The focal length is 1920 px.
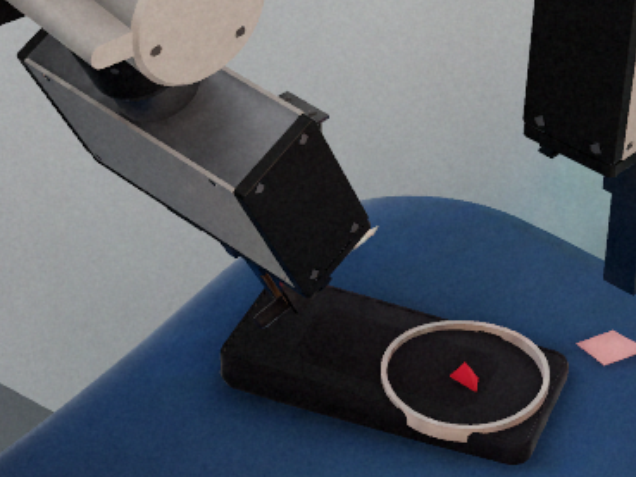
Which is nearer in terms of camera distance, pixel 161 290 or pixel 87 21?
pixel 87 21

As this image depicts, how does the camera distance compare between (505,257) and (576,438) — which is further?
(505,257)

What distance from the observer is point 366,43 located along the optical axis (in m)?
1.537

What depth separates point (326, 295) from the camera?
3.297 feet

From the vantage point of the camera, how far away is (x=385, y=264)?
1053mm

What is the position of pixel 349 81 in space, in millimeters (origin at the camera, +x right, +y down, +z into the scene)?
(25, -128, 1570)

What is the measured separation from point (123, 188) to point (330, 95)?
30.8cm

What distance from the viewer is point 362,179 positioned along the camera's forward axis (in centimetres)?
161.6

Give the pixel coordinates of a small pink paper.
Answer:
(605, 343)

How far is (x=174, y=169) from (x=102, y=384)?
0.742 ft

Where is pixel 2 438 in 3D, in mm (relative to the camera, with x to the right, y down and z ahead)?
(-332, 211, 2051)

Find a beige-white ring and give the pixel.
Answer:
(514, 338)

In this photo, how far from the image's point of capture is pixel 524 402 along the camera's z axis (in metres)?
0.944

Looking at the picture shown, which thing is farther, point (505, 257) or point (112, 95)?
point (505, 257)

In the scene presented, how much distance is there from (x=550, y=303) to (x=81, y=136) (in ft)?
0.935

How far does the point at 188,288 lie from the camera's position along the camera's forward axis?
1834 mm

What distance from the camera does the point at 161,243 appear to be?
1.826 m

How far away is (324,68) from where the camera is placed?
1579 millimetres

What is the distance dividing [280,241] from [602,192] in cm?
71.7
